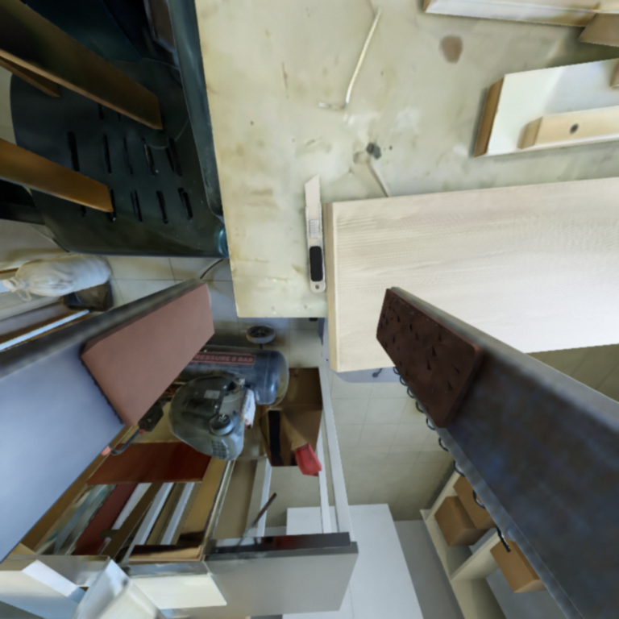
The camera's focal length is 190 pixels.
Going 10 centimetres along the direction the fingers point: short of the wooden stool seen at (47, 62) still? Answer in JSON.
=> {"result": true}
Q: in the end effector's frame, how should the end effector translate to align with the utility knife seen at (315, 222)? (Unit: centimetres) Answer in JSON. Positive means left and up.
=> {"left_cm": -2.0, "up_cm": 4.5}
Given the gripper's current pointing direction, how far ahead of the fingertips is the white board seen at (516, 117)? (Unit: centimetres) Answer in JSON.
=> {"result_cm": 18.7}
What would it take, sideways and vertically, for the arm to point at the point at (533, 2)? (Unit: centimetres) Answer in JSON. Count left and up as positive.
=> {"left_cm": -22.4, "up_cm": 23.4}
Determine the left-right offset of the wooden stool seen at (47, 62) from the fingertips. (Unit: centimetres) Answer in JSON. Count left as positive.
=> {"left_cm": 28.4}
